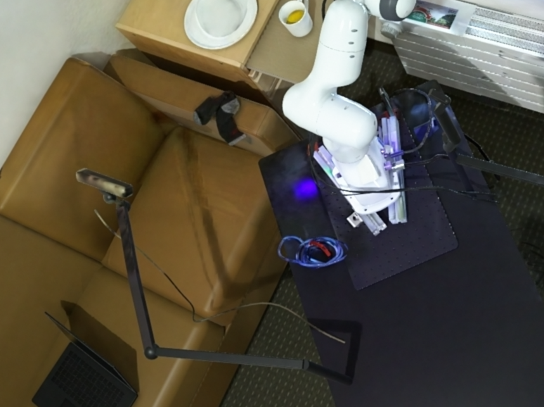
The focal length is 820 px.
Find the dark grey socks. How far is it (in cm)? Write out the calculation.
Position in the image: (229, 106)
Opposite edges: (209, 96), (233, 144)
Apparent span = √((233 − 209)² + (144 − 96)²) = 54 px
Real span ≈ 17.7 cm
Distance from the camera = focal length × real span / apparent span = 820 × 17.7 / 54 = 268.8 cm
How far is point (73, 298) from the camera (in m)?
2.817
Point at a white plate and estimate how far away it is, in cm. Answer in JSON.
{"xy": [217, 5], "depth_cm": 280.2}
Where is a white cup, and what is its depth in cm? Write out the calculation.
Position in the image: (300, 31)
Opposite edges: (289, 1), (308, 32)
Apparent span = √((308 − 289)² + (32 − 1)²) = 36 px
Real span ≈ 11.9 cm
Distance from the camera = focal length × real span / apparent span = 820 × 11.9 / 36 = 271.1 cm
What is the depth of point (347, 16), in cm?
187.6
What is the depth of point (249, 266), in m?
2.782
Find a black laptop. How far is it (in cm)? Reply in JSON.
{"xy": [90, 380], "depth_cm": 266.6}
